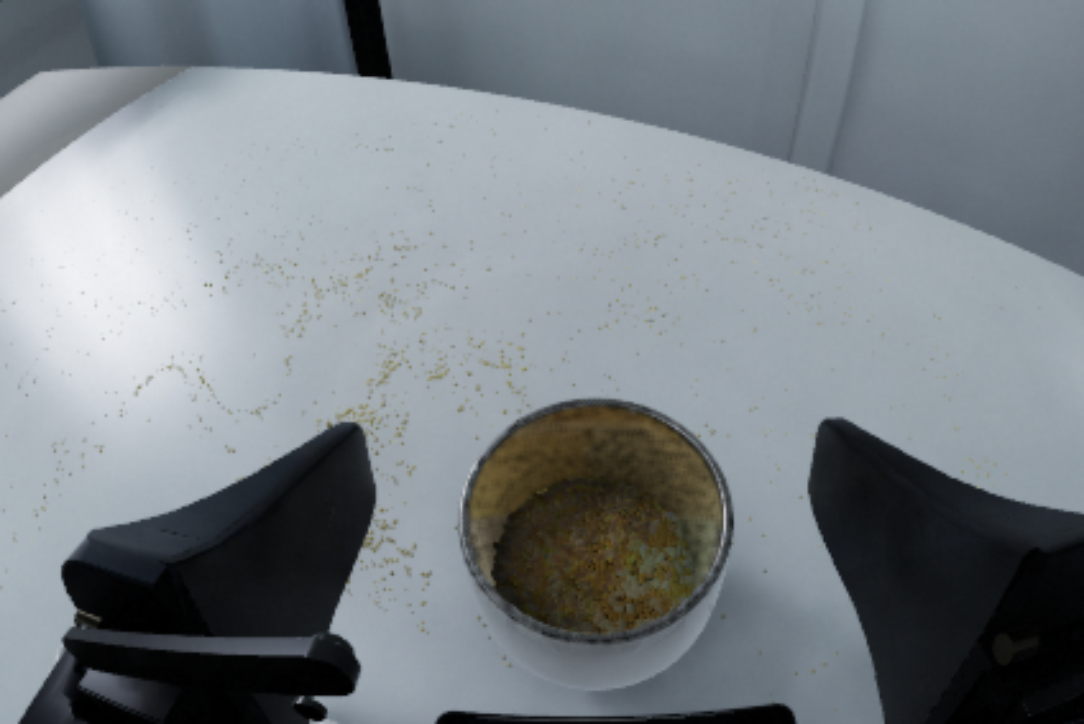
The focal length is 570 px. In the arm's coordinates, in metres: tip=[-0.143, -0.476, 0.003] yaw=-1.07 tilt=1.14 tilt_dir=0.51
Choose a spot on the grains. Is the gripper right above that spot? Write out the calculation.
Grains: pixel (584, 561)
Spot straight below the gripper: (594, 555)
Error right in the picture ≈ -0.003 m
Error up in the picture ≈ -0.004 m
Picture right, in the arm's axes = (cos(yaw), sin(yaw)) = (cos(-1.07), sin(-1.07)) = (0.480, -0.877)
Picture up, in the arm's axes = (-sin(yaw), cos(yaw)) = (0.877, 0.480)
Move = error right × picture right + error up × picture up = -0.003 × (0.480, -0.877) + (-0.004) × (0.877, 0.480) = (-0.005, 0.001) m
Goal = tip + move = (-0.143, -0.476) + (-0.005, 0.001) = (-0.148, -0.475) m
Distance to move = √((-0.005)² + 0.001²) = 0.005 m
Lined up (within 0.02 m)? 0.005 < 0.02, so yes
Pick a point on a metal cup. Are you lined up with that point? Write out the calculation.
Metal cup: pixel (648, 466)
Spot straight below the gripper: (594, 555)
Error right in the picture ≈ 0.016 m
Error up in the picture ≈ 0.023 m
Picture right, in the arm's axes = (cos(yaw), sin(yaw)) = (cos(-1.07), sin(-1.07)) = (0.480, -0.877)
Picture up, in the arm's axes = (-sin(yaw), cos(yaw)) = (0.877, 0.480)
Move = error right × picture right + error up × picture up = 0.016 × (0.480, -0.877) + 0.023 × (0.877, 0.480) = (0.028, -0.003) m
Goal = tip + move = (-0.143, -0.476) + (0.028, -0.003) = (-0.115, -0.479) m
Distance to move = √(0.028² + (-0.003)²) = 0.028 m
Lined up (within 0.02 m)? 0.028 ≥ 0.02, so no
